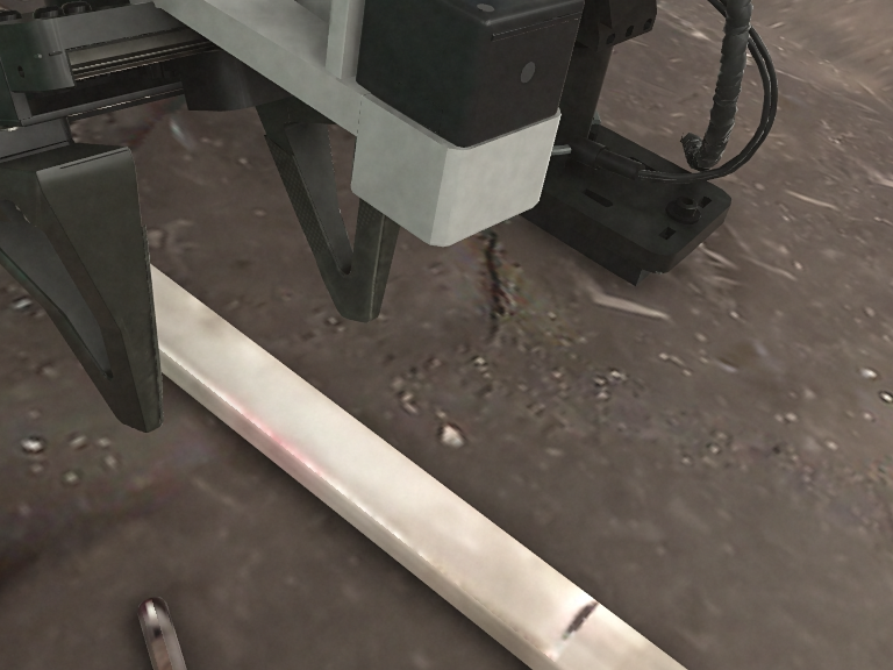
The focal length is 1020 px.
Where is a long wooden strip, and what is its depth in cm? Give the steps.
Pixel: (411, 520)
Edges: (366, 536), (419, 466)
Size in the image = √((419 − 366)² + (536 − 466)²) = 88 px
Actual size ≈ 2.8 cm
Distance from the camera = focal length × actual size ÷ size in the image = 1020 × 2.8 ÷ 88 = 32.5 cm
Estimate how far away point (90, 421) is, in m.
0.33
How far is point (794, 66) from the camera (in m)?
0.65
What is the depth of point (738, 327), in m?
0.44
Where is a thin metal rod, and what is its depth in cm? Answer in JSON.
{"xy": [157, 617], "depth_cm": 28.1}
